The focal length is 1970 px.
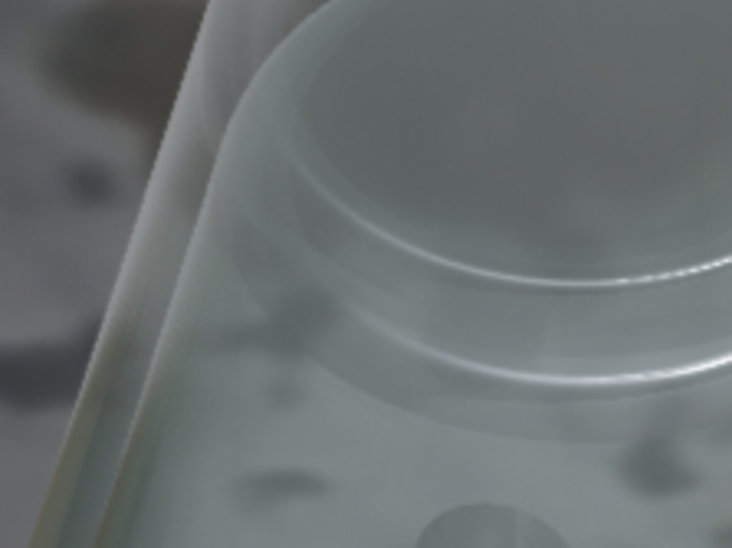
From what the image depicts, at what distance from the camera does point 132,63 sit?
148mm

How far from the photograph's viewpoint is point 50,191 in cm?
15.8

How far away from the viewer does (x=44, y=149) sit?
0.155m

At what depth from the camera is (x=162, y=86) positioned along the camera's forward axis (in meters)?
0.149

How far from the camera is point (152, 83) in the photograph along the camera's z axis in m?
0.149
